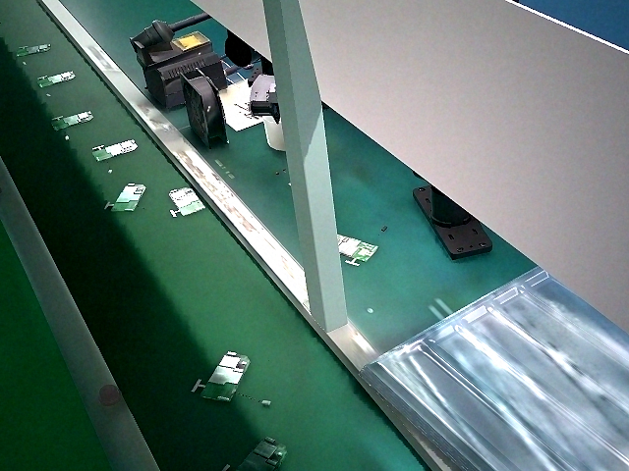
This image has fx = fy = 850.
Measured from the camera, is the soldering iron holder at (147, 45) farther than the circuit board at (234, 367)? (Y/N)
Y
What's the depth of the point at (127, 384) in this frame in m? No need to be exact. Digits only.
1.2
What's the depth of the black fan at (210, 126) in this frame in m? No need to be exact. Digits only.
1.7
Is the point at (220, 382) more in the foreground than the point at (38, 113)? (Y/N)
Y
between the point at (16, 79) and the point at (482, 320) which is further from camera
point at (16, 79)
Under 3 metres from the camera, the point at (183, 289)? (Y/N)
Y
